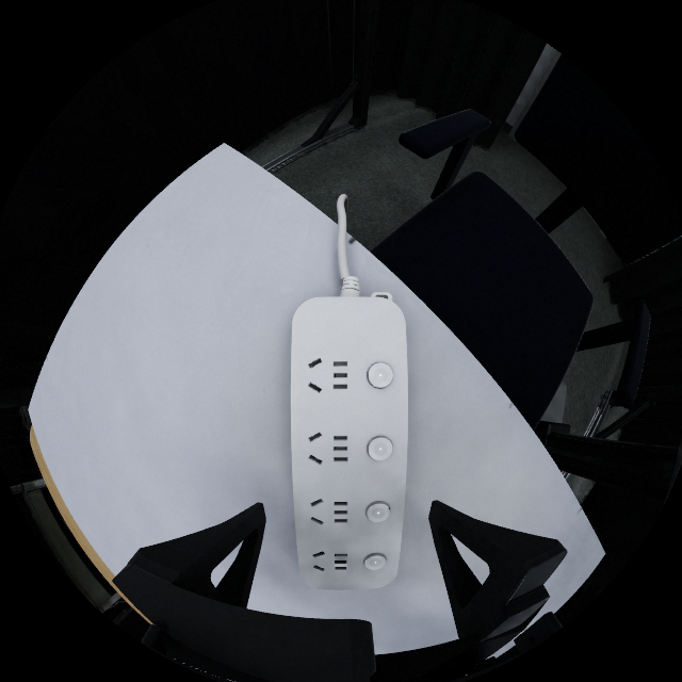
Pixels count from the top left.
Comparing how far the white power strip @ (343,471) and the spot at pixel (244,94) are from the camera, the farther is the spot at pixel (244,94).
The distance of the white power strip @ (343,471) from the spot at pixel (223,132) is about 137.9 cm.
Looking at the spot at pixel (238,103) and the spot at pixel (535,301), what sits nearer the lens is the spot at pixel (535,301).
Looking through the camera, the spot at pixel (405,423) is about 13.3 cm away.
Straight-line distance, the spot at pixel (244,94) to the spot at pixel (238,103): 6.2 cm.
